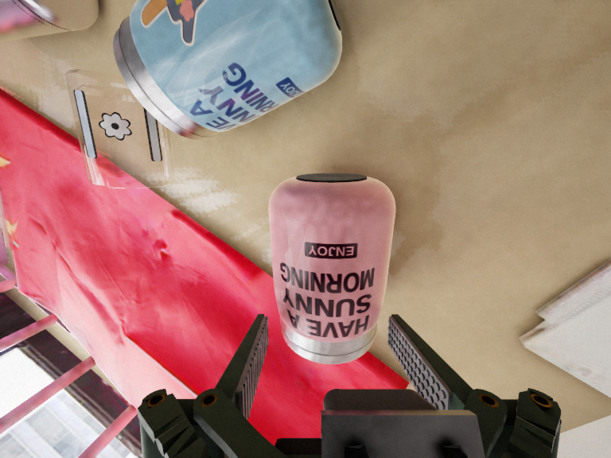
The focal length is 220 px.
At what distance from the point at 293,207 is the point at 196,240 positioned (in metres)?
0.170

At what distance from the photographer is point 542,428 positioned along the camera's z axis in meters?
0.075

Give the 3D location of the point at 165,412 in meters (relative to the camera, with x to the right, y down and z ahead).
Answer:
(-0.050, 0.065, 0.079)

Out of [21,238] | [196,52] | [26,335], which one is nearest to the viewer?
[196,52]

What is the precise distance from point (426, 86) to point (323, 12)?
0.279 feet

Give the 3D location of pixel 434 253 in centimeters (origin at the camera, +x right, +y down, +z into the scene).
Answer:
(10.4, 2.0, 17.9)

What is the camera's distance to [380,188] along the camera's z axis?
127mm

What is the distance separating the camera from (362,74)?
0.157 metres

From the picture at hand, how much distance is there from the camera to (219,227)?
250 mm

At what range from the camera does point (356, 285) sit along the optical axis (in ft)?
0.417

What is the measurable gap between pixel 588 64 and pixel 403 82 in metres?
0.092

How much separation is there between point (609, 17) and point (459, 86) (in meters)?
0.066

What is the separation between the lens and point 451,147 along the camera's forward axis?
15.3 cm

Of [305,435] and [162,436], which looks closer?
[162,436]

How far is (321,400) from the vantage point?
0.245 m

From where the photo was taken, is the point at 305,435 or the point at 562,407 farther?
the point at 305,435

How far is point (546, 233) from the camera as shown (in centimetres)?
15.0
